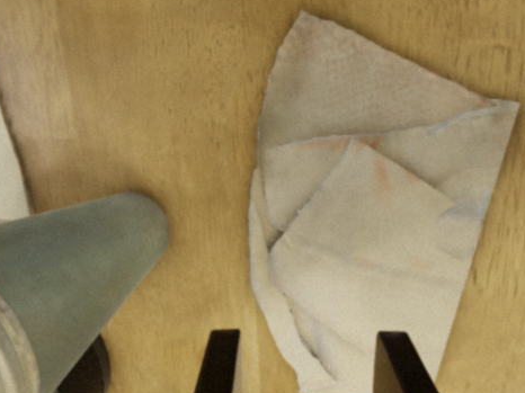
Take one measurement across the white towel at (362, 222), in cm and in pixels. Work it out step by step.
Actual size: about 13.9 cm
Edge pixels: (249, 188), (473, 256)
Size in pixels = sqrt((473 - 249)^2 + (256 - 188)^2) = 234 px
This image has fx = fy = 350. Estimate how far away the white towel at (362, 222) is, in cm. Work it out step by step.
Distance from the camera = focal length * actual size / size in pixels = 350 * 13.9 / 234 = 20.8 cm
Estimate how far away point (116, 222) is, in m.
0.205
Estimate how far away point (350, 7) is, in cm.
19.7
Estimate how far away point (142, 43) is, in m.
0.229
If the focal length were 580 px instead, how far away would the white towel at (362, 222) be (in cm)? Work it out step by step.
Distance from the camera = focal length * actual size / size in pixels = 580 * 13.9 / 234 = 34.5 cm
